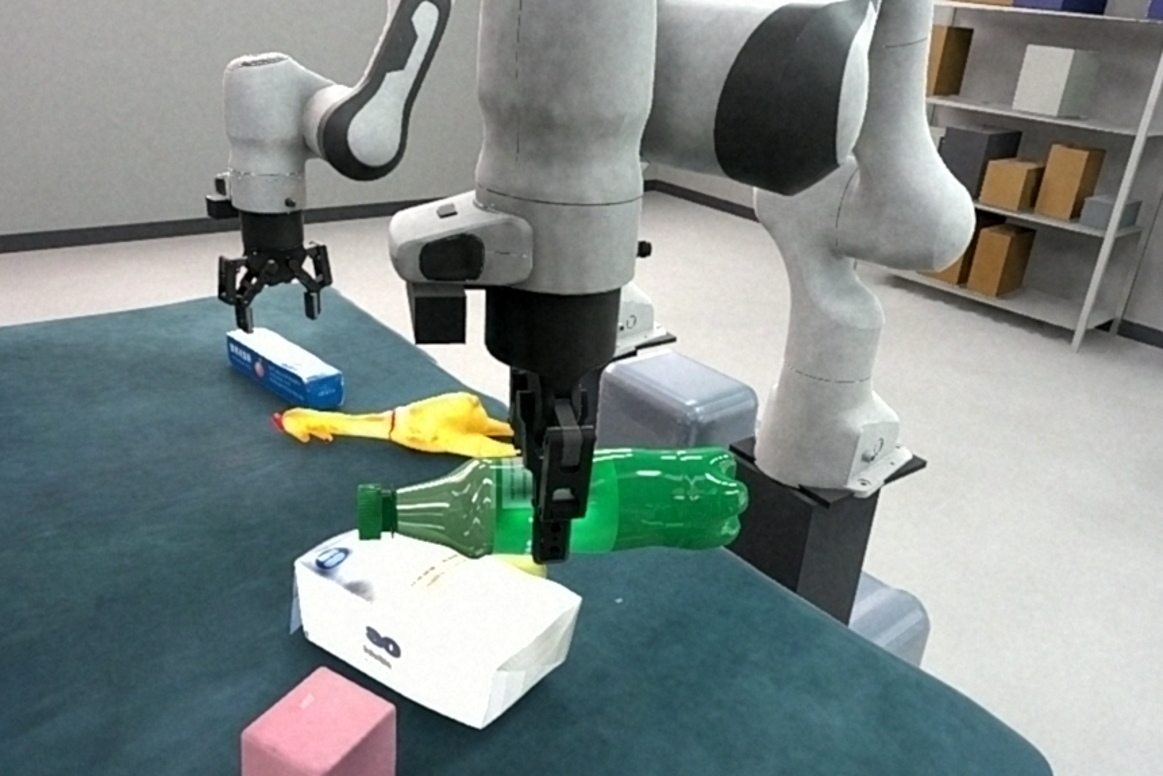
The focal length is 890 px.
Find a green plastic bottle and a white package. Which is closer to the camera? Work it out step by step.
Green plastic bottle: at (651, 492), depth ≈ 54.5 cm
White package: at (447, 661), depth ≈ 65.7 cm
Compare the depths: 54.5 < 65.7
Answer: green plastic bottle
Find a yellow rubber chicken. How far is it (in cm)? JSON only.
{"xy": [414, 429], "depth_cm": 107.6}
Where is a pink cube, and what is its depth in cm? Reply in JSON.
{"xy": [342, 764], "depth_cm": 57.6}
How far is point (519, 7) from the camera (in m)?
0.40
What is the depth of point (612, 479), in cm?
54.0
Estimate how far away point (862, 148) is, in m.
0.92
